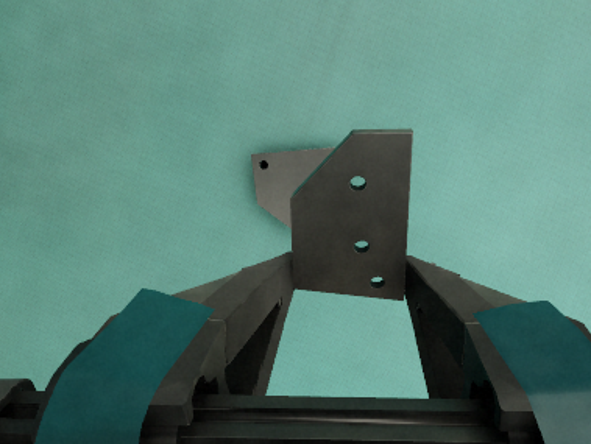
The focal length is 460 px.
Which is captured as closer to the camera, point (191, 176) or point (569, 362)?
point (569, 362)

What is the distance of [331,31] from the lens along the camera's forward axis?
24.3 cm

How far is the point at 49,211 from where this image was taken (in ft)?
0.939

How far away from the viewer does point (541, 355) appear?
81 millimetres

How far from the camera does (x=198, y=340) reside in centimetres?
9.2

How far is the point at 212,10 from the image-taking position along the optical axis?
0.818ft

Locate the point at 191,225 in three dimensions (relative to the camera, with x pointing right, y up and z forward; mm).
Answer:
(-59, -2, 276)

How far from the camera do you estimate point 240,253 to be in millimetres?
275

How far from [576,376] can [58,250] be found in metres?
0.286

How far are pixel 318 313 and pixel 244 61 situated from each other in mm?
151

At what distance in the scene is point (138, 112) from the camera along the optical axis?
267 mm

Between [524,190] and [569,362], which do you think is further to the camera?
[524,190]

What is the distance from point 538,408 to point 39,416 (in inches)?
3.30

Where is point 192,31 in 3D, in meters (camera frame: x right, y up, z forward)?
(-0.053, 0.102, 0.253)

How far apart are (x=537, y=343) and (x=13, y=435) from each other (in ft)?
0.325

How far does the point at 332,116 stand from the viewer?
251 millimetres
